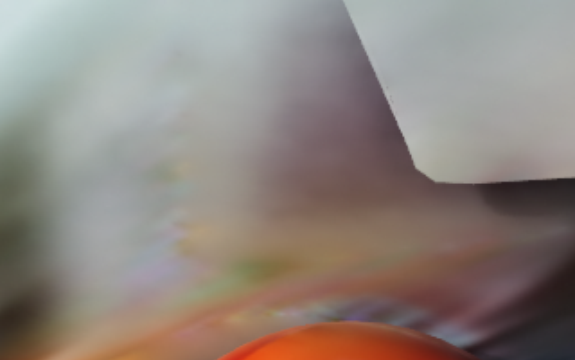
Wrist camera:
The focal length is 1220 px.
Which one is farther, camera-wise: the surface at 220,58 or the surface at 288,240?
The surface at 288,240.
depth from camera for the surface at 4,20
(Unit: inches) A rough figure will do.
5 inches.
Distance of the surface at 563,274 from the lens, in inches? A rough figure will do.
6 inches.
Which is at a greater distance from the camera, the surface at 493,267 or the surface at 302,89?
The surface at 493,267.
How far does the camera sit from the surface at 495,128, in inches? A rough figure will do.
5 inches.
